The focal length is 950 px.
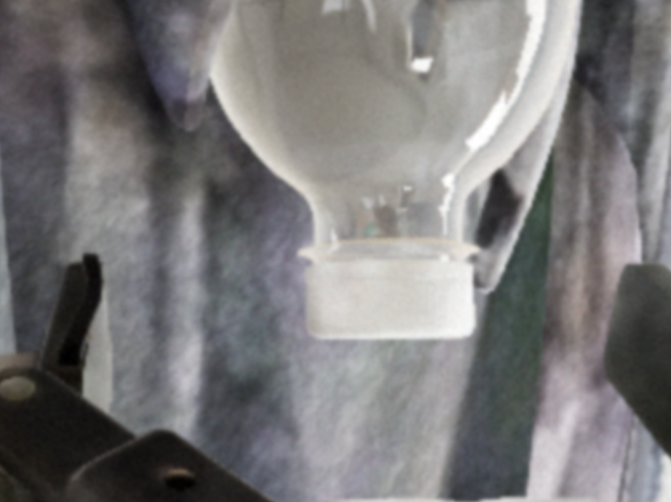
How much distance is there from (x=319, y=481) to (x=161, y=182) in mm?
78

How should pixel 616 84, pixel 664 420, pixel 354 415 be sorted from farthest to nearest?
pixel 616 84
pixel 354 415
pixel 664 420

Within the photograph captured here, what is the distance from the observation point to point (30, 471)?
0.097 m

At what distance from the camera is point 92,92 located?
0.156 m

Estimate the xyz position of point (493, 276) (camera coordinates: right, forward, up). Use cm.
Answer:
(2.9, 18.1, -0.5)

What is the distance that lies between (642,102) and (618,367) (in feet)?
0.655

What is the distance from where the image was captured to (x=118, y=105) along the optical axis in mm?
158

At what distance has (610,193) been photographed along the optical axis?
0.340m

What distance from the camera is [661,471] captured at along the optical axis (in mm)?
259

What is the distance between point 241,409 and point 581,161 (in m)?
0.190

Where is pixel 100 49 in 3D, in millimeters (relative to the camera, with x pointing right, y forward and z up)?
(-39, 155, 34)

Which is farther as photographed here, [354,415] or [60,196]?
[354,415]

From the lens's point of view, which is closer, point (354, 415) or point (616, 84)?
point (354, 415)

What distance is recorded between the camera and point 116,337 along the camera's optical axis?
17.2 cm

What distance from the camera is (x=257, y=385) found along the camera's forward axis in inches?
7.42

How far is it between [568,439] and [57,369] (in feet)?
0.829

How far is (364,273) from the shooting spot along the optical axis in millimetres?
154

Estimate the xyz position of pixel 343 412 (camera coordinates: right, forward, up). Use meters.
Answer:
(0.001, 0.202, -0.034)

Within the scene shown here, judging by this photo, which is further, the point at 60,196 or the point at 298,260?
the point at 298,260

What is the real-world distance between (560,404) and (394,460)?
0.434 ft

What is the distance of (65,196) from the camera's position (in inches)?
6.28

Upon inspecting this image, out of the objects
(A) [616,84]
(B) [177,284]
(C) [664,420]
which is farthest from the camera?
(A) [616,84]

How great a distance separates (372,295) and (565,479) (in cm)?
21.4
